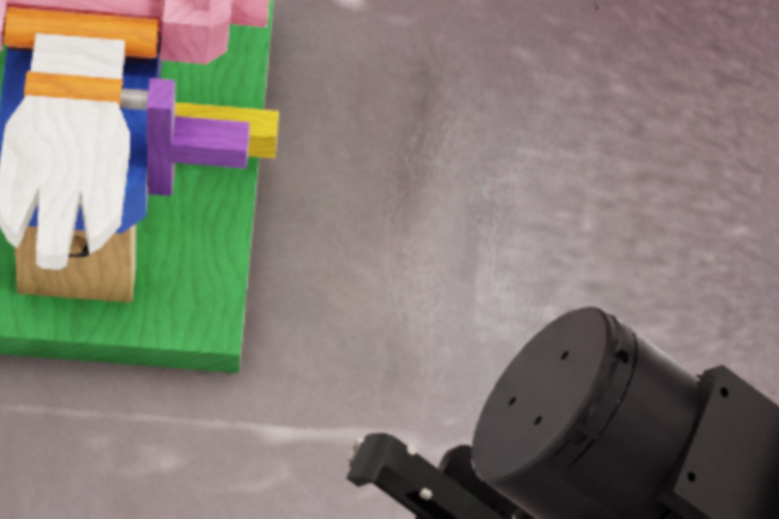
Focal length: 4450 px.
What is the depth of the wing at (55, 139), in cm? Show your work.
True span ≈ 4.4 cm
Opposite edges: (3, 135), (129, 146)
Apparent span = √((129 − 3)² + (146 − 135)²) = 126 px
Depth = focal length × true span / apparent span = 4450 × 4.4 / 126 = 155.4 cm
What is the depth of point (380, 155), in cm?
176.3
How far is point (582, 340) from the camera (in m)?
1.32
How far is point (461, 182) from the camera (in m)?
1.76
